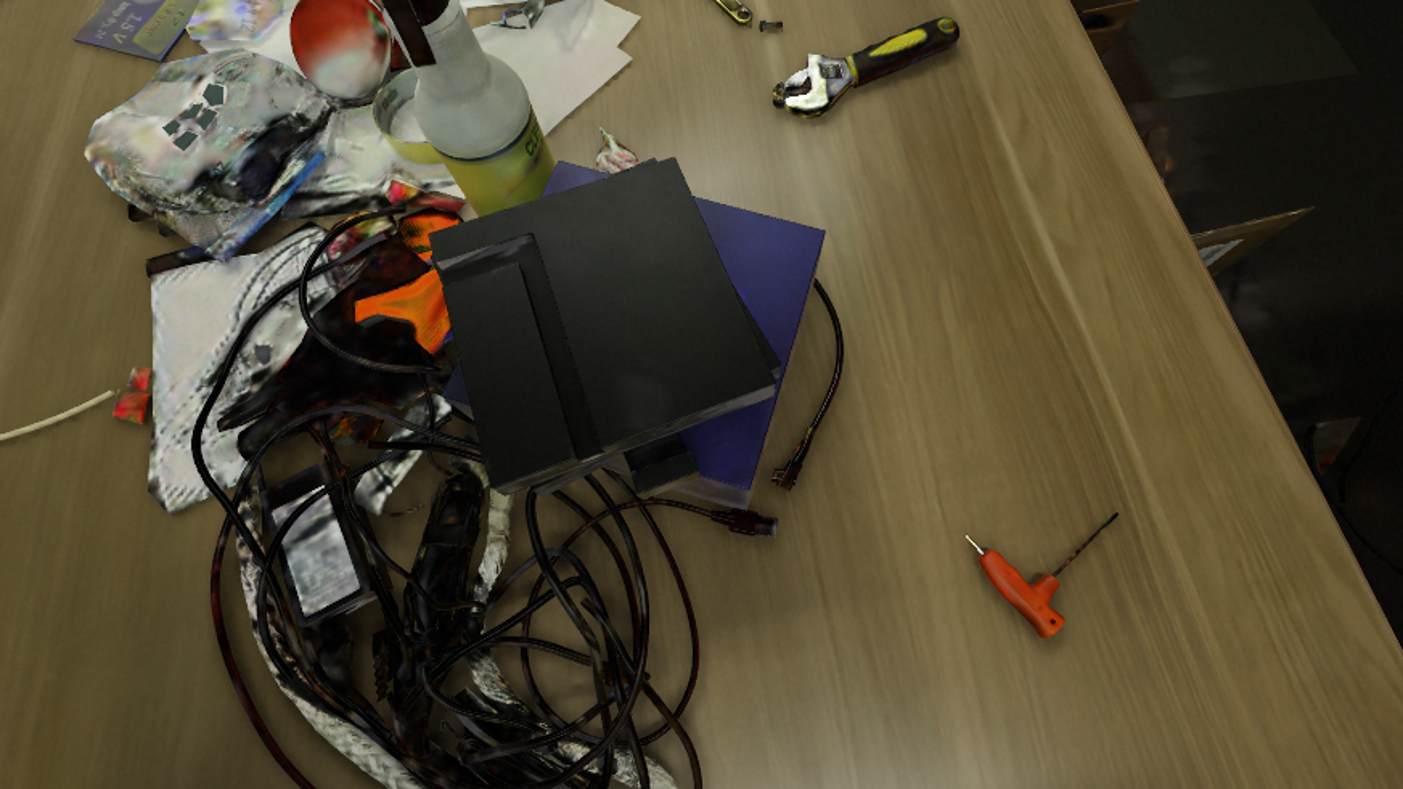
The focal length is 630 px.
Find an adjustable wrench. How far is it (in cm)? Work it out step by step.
Position in the image: (900, 50)
Endpoints: (774, 106), (946, 16)
Apparent size = √((946 - 774)² + (106 - 16)²) = 194 px
Real size ≈ 17.5 cm
Distance from the camera = focal length × real size / apparent size = 630 × 17.5 / 194 = 56.8 cm
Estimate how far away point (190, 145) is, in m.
0.492
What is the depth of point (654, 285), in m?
0.335
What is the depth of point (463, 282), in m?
0.336
